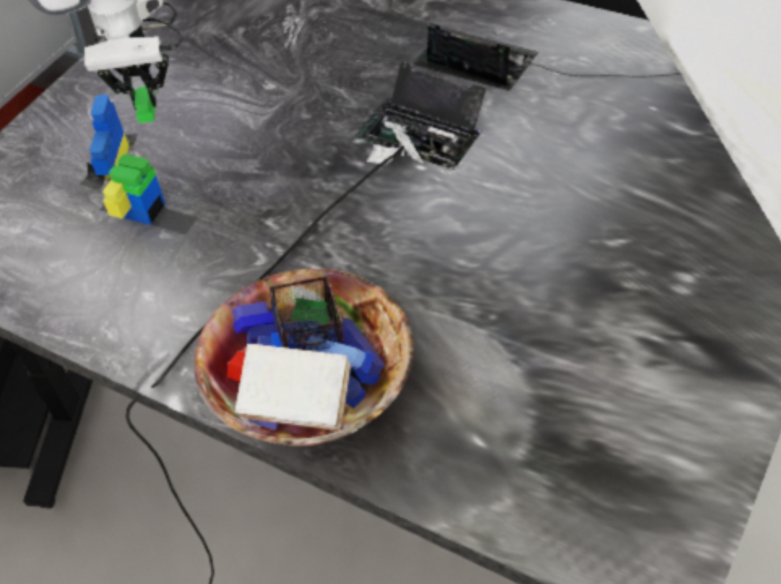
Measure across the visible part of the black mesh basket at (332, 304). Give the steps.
Real span ≈ 10.9 cm
Edge pixels: (274, 322), (339, 310)
Span in the image = √((339 - 274)² + (322 - 310)²) = 66 px
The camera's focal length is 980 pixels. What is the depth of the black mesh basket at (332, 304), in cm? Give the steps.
Depth = focal length · real span / span in the image = 980 · 10.9 / 66 = 161.8 cm
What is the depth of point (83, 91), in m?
2.175
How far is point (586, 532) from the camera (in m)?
1.445
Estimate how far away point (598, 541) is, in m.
1.436
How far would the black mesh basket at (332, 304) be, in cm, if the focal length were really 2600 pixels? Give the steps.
Depth = focal length · real span / span in the image = 2600 · 10.9 / 66 = 429.4 cm
